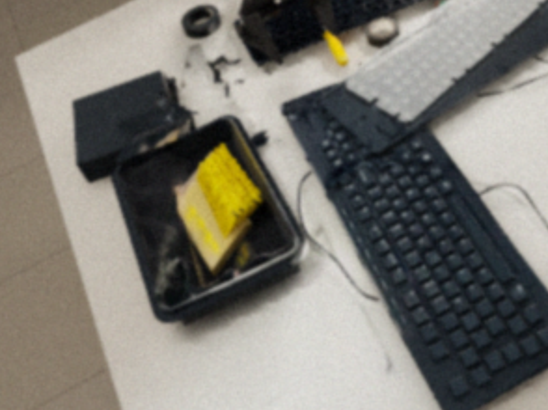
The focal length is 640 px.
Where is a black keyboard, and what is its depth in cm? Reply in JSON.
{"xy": [500, 319], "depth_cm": 63.2}
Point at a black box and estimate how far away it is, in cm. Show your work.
Location: (101, 138)
Edges: (74, 147), (176, 92)
Span in pixels = √((176 − 74)² + (147 − 92)²) = 116 px
True span ≈ 17.3 cm
Distance = focal length × true span / span in pixels = 640 × 17.3 / 116 = 95.4 cm
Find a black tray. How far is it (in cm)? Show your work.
Location: (150, 213)
Edges: (134, 253), (277, 186)
Span in pixels = √((277 − 134)² + (253 − 186)²) = 158 px
True span ≈ 18.7 cm
Distance = focal length × true span / span in pixels = 640 × 18.7 / 158 = 75.7 cm
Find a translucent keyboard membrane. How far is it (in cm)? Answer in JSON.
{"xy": [414, 88], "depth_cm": 84.5}
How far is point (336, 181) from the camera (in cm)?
77.9
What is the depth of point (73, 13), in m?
2.603
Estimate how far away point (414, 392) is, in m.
0.621
